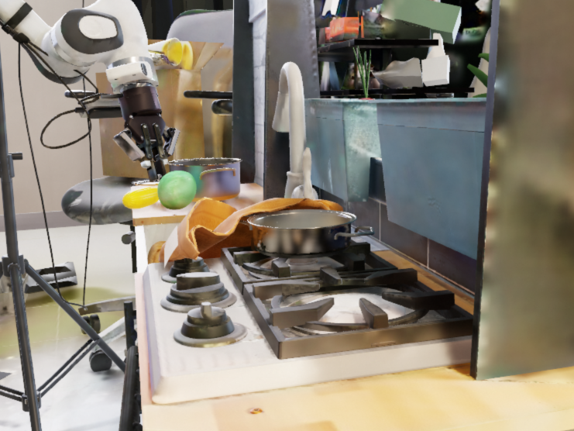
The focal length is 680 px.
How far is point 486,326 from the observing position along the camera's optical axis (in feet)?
1.339

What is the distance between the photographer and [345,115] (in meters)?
0.769

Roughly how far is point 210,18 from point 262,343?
1.986 m

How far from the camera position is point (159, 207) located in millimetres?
1111

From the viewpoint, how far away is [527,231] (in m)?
0.404

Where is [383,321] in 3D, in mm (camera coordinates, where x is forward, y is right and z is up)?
(436, 62, -68)

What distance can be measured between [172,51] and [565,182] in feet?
5.632

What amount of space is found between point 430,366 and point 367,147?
39.4cm

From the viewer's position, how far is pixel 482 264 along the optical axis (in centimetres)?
40.2

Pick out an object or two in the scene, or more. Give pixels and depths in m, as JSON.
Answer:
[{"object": "grey faucet spout", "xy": [286, 118], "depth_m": 0.951}, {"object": "pot", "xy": [326, 238], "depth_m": 0.584}, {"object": "tripod stand", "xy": [8, 266], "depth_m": 1.501}, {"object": "stove knob", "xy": [220, 325], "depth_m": 0.455}, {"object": "round green toy", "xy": [172, 195], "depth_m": 1.056}, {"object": "long yellow toy", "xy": [138, 202], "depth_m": 1.079}]

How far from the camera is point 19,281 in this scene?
148.8 cm

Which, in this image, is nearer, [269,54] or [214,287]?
[214,287]

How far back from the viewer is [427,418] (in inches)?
14.51

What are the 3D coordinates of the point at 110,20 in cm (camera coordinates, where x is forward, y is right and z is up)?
(125.1, -32.3, 35.7)

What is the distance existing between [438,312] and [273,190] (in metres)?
0.590

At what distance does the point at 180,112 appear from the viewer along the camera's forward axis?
1.944 metres

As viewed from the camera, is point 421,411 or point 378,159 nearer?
point 421,411

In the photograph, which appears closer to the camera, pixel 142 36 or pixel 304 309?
pixel 304 309
